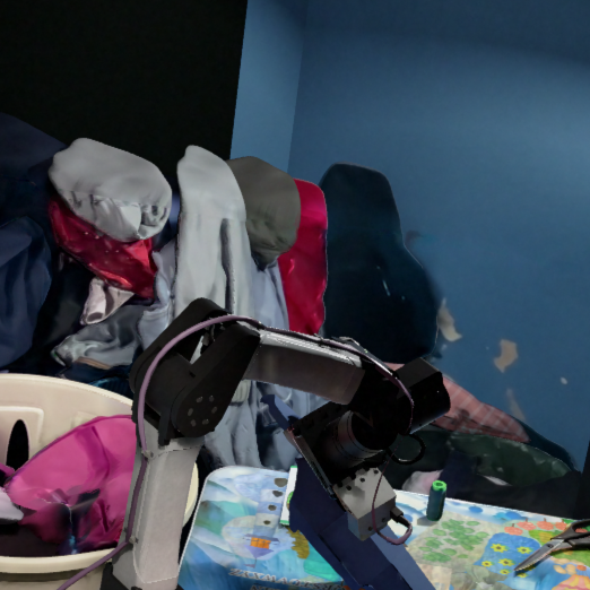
How much distance separates the camera from the pale grey cloth at (x=101, y=181)?
A) 29 ft
B) 17 ft
C) 10 ft
D) 6 ft
C) 10 ft

Depth reading at pixel (x=265, y=466)?
A) 10 ft
B) 5 ft
C) 3 ft
D) 1 ft
A) 10 ft

Between pixel (x=156, y=404) and pixel (x=552, y=500), how much farther out is the latter?
A) 7 ft
B) 3 ft
B) 3 ft

Can you estimate how far pixel (x=156, y=404) is from the pale grey cloth at (x=101, y=181)?
A) 11 ft
B) 3 ft
C) 6 ft
D) 1 ft
B) 3 ft

Checking: how far is pixel (x=86, y=162) from my camera right now?
A) 10 ft
B) 6 ft
A) 10 ft

What is the distance between the camera and pixel (x=168, y=15)?
A) 3 ft
B) 12 ft
C) 6 ft
D) 22 ft
B) 12 ft

Tell me the distance from the viewpoint to pixel (x=107, y=57).
A) 74 ft
B) 21 ft
C) 11 ft
D) 40 ft
C) 11 ft

Between pixel (x=552, y=500) and pixel (x=86, y=162), how far is it?
A) 1 ft
B) 3 ft
B) 3 ft

